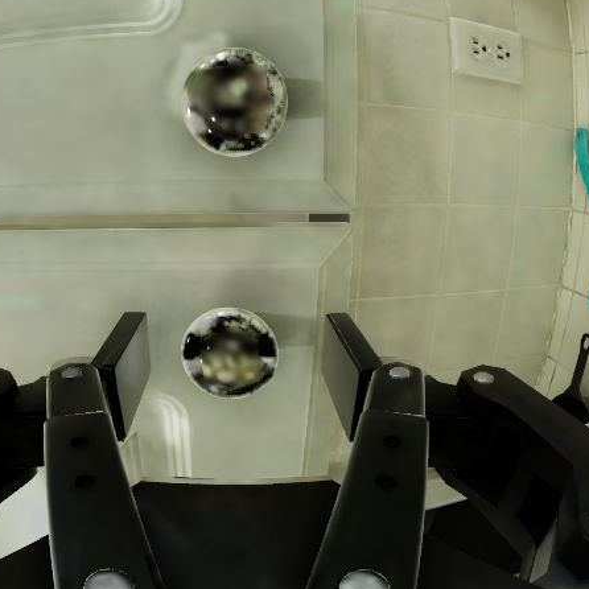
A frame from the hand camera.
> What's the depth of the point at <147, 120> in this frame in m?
0.119
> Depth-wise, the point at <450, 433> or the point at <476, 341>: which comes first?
point at <450, 433>
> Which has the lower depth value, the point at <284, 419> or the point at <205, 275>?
point at <205, 275>
